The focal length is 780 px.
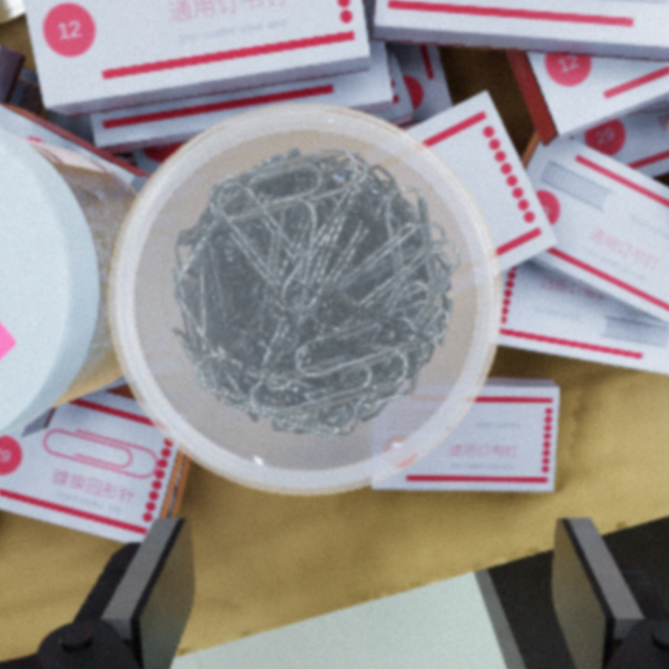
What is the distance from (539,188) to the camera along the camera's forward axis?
0.612 ft

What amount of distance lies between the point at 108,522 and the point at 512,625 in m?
0.182

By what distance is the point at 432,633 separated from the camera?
1.214 metres

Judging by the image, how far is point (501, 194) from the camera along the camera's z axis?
6.88 inches

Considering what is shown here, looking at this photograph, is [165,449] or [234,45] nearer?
[234,45]

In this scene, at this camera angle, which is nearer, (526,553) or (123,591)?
(123,591)

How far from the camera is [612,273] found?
0.189 m

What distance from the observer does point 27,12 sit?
160mm

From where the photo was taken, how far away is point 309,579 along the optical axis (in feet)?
0.800

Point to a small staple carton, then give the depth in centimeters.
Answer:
(610,202), 18.7 centimeters

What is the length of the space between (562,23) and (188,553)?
0.452 feet

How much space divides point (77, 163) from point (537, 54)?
102mm

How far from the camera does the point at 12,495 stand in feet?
0.699

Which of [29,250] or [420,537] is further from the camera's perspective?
[420,537]

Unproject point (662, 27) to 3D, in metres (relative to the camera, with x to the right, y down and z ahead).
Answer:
(0.070, -0.065, 0.161)

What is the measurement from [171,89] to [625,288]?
0.116m

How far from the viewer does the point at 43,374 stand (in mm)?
136

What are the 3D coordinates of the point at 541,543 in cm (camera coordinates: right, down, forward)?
(6.4, 6.4, 24.0)
